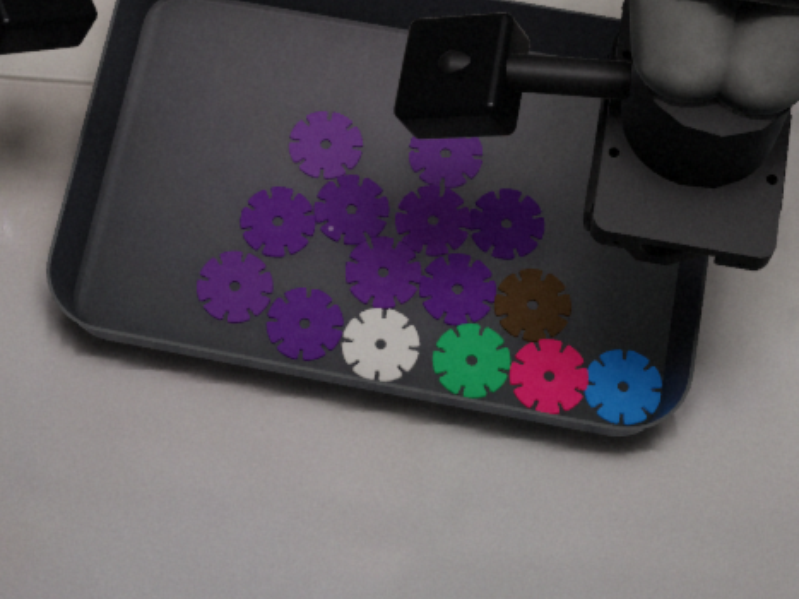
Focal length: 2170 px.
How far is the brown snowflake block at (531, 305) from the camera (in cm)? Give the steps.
Physical size: about 3.3 cm
Endpoints: (494, 305), (571, 305)
Size in pixels = 571 - 494 = 77 px
Depth = focal length * physical size / size in pixels = 2170 * 3.3 / 77 = 93.0 cm
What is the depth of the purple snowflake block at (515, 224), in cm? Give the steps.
Physical size: about 3.2 cm
Endpoints: (470, 224), (544, 224)
Size in pixels = 544 - 470 = 74 px
Depth = focal length * physical size / size in pixels = 2170 * 3.2 / 74 = 93.8 cm
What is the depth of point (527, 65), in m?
0.781
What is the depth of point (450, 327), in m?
0.923
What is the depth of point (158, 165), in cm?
95.7
